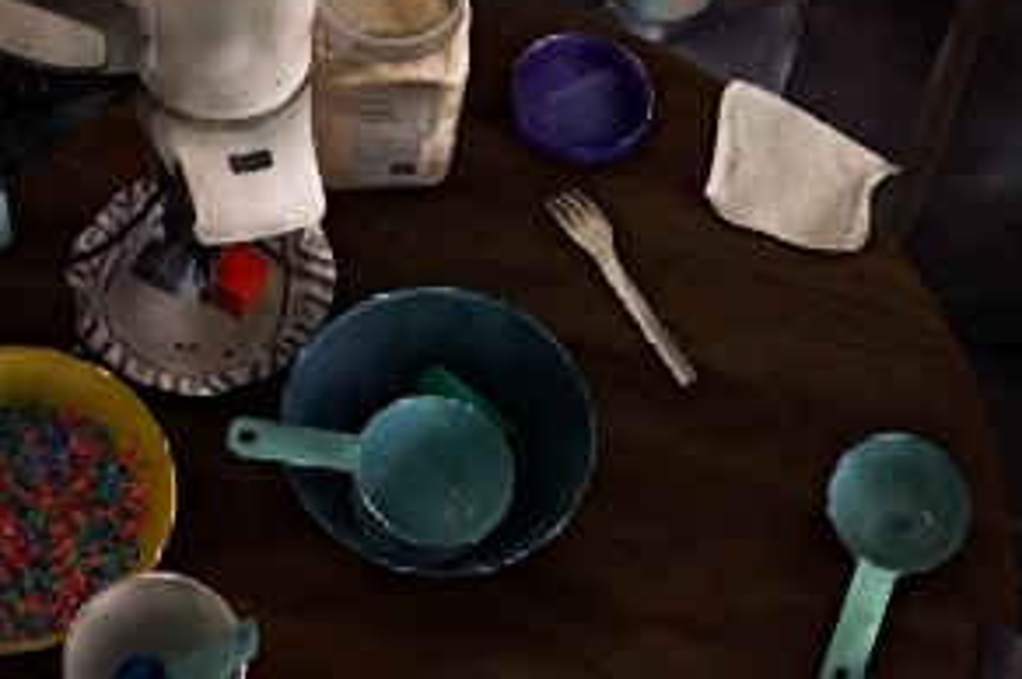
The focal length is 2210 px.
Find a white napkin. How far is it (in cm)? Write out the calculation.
Position in the image: (771, 169)
Edge pixels: (717, 141), (867, 212)
Size in the image = √((867 − 717)² + (212 − 141)²) = 166 px
Real size ≈ 10.6 cm
Distance = focal length × real size / size in the image = 2210 × 10.6 / 166 = 141.1 cm
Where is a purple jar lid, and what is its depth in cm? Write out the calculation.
Position in the image: (586, 117)
Edge pixels: (511, 74), (647, 120)
Size in the image = √((647 − 511)² + (120 − 74)²) = 144 px
Real size ≈ 9.3 cm
Distance = focal length × real size / size in the image = 2210 × 9.3 / 144 = 142.7 cm
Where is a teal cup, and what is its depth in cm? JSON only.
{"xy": [453, 481], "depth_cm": 127.0}
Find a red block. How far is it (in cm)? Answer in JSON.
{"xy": [236, 278], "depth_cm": 126.0}
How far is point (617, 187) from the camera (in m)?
1.403
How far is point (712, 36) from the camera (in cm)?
242.7
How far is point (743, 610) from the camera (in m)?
1.257
